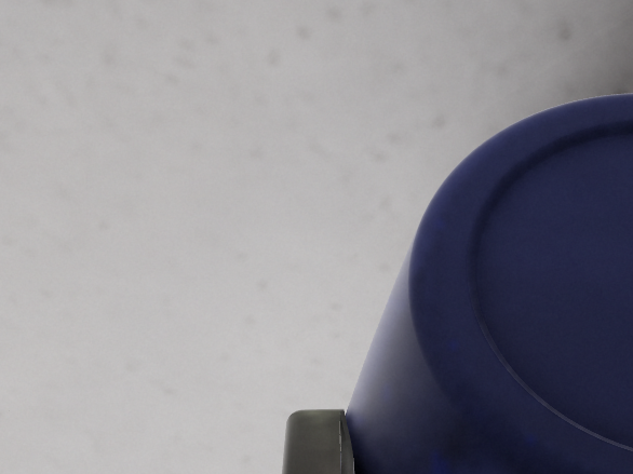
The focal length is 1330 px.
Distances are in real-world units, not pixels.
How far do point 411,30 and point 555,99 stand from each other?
0.086 ft

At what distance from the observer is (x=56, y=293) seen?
235 millimetres

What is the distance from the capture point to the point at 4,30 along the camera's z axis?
19.3 cm

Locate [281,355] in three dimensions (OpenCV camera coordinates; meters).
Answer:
(-0.007, 0.022, 0.248)

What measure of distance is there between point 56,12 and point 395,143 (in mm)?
55

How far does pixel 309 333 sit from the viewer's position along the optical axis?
0.243 metres

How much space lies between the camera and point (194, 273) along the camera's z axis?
0.231 m

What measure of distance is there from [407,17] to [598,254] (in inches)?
2.81

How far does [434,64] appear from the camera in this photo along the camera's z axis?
0.197 meters

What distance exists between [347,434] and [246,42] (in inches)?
2.67

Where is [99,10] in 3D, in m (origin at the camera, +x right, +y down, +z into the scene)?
(-0.031, -0.032, 0.190)

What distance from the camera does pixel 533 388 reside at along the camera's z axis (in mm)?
120

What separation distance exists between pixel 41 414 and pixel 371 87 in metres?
0.104

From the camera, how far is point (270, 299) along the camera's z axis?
23.6cm

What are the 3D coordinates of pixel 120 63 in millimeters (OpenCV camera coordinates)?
(-29, -26, 197)

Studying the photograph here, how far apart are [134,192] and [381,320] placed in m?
0.084

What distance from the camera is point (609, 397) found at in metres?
0.119

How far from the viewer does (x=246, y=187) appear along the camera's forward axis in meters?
0.216
